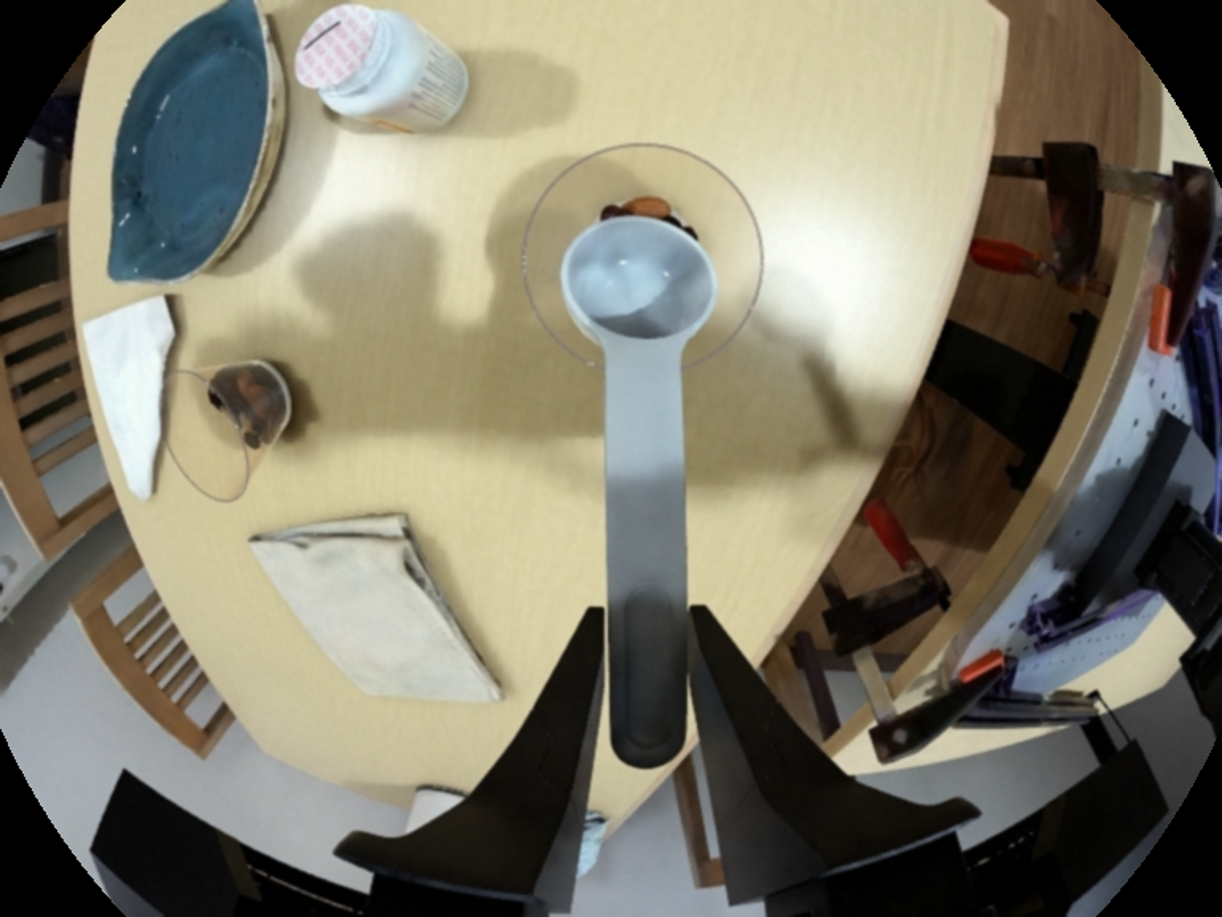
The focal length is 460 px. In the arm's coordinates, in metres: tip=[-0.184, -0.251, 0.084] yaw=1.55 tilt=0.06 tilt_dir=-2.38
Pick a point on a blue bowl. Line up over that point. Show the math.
Blue bowl: at (194, 210)
Spot straight below the gripper: (637, 392)
Gap right in the image ≈ -0.287 m
Gap up in the image ≈ 0.142 m
Image right, in the arm's axes = (cos(yaw), sin(yaw)) = (cos(1.55), sin(1.55)) = (0.021, 1.000)
Image up, in the arm's axes = (-sin(yaw), cos(yaw)) = (-1.000, 0.021)
Move = gap right * image right + gap up * image up = -0.287 * (0.021, 1.000) + 0.142 * (-1.000, 0.021) = (-0.148, -0.284) m
Target = tip + move = (-0.184, -0.251) + (-0.148, -0.284) = (-0.332, -0.535) m
Distance to move = sqrt((-0.148)^2 + (-0.284)^2) = 0.320 m
Lined up already (within 0.02 m)? 0.320 >= 0.02, so no
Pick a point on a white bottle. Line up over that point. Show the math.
White bottle: at (376, 56)
Spot straight below the gripper: (637, 392)
Gap right in the image ≈ -0.096 m
Gap up in the image ≈ 0.164 m
Image right, in the arm's axes = (cos(yaw), sin(yaw)) = (cos(1.55), sin(1.55)) = (0.021, 1.000)
Image up, in the arm's axes = (-sin(yaw), cos(yaw)) = (-1.000, 0.021)
Move = gap right * image right + gap up * image up = -0.096 * (0.021, 1.000) + 0.164 * (-1.000, 0.021) = (-0.166, -0.093) m
Target = tip + move = (-0.184, -0.251) + (-0.166, -0.093) = (-0.350, -0.344) m
Distance to move = sqrt((-0.166)^2 + (-0.093)^2) = 0.190 m
Lined up already (within 0.02 m)? 0.190 >= 0.02, so no
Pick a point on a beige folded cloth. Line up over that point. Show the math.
Beige folded cloth: at (411, 629)
Spot straight below the gripper: (637, 392)
Gap right in the image ≈ -0.177 m
Gap up in the image ≈ -0.198 m
Image right, in the arm's axes = (cos(yaw), sin(yaw)) = (cos(1.55), sin(1.55)) = (0.021, 1.000)
Image up, in the arm's axes = (-sin(yaw), cos(yaw)) = (-1.000, 0.021)
Move = gap right * image right + gap up * image up = -0.177 * (0.021, 1.000) + (-0.198) * (-1.000, 0.021) = (0.194, -0.181) m
Target = tip + move = (-0.184, -0.251) + (0.194, -0.181) = (0.010, -0.432) m
Distance to move = sqrt(0.194^2 + (-0.181)^2) = 0.265 m
Lined up already (within 0.02 m)? 0.265 >= 0.02, so no
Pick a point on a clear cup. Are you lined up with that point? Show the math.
Clear cup: at (221, 460)
Spot straight below the gripper: (637, 392)
Gap right in the image ≈ -0.280 m
Gap up in the image ≈ -0.029 m
Image right, in the arm's axes = (cos(yaw), sin(yaw)) = (cos(1.55), sin(1.55)) = (0.021, 1.000)
Image up, in the arm's axes = (-sin(yaw), cos(yaw)) = (-1.000, 0.021)
Move = gap right * image right + gap up * image up = -0.280 * (0.021, 1.000) + (-0.029) * (-1.000, 0.021) = (0.023, -0.281) m
Target = tip + move = (-0.184, -0.251) + (0.023, -0.281) = (-0.161, -0.532) m
Distance to move = sqrt(0.023^2 + (-0.281)^2) = 0.282 m
Lined up (within 0.02 m)? 0.282 >= 0.02, so no
